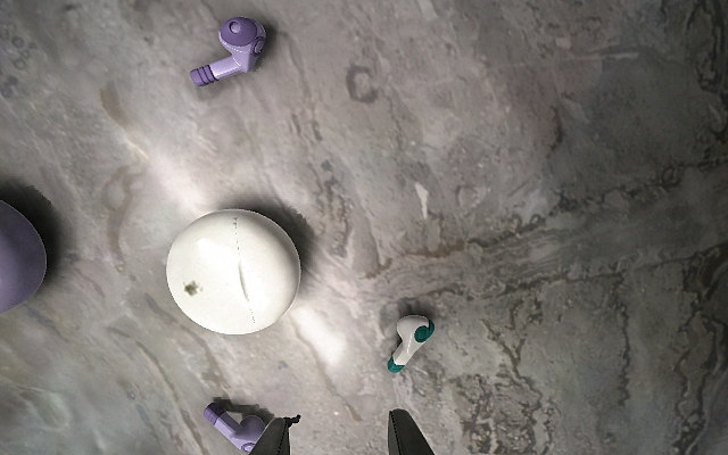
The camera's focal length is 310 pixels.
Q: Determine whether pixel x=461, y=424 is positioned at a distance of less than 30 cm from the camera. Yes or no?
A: Yes
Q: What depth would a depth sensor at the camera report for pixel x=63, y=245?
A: Approximately 12.8 cm.
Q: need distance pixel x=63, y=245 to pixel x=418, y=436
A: Somewhere around 15.4 cm.
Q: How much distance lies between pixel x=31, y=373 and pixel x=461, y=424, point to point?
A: Estimated: 20.4 cm.
